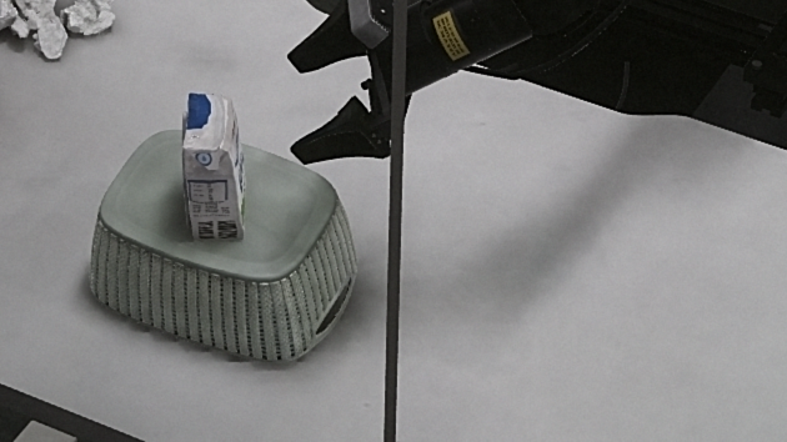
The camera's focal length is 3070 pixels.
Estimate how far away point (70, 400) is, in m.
2.501
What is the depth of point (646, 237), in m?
2.671
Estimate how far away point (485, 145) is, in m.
2.767
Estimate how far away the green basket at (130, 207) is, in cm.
259.3
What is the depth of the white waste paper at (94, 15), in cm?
286.5
